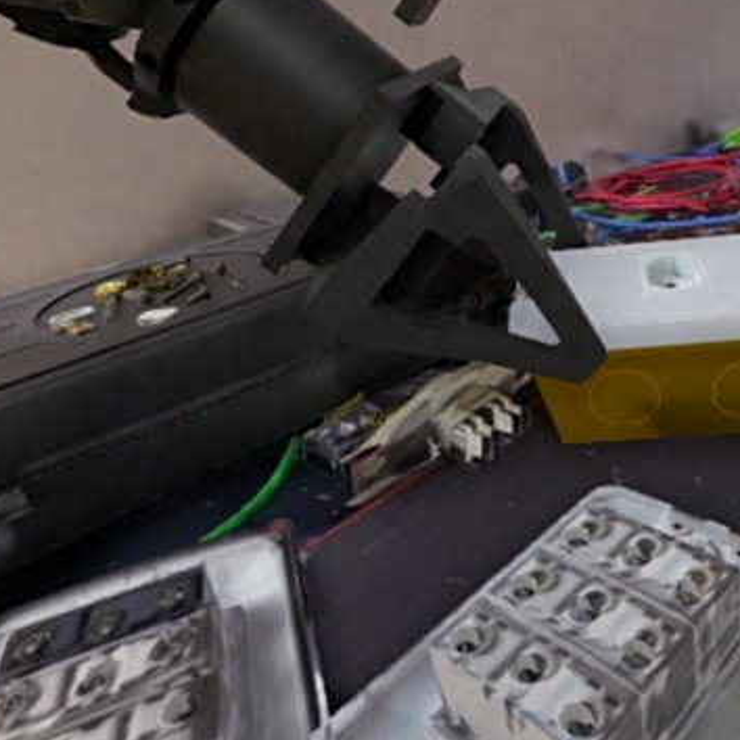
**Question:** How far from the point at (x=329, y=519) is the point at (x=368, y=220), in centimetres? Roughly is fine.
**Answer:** 10 cm.

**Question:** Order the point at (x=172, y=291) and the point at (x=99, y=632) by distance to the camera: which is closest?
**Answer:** The point at (x=99, y=632).

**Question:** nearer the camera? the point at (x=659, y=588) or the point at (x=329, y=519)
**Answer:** The point at (x=659, y=588).

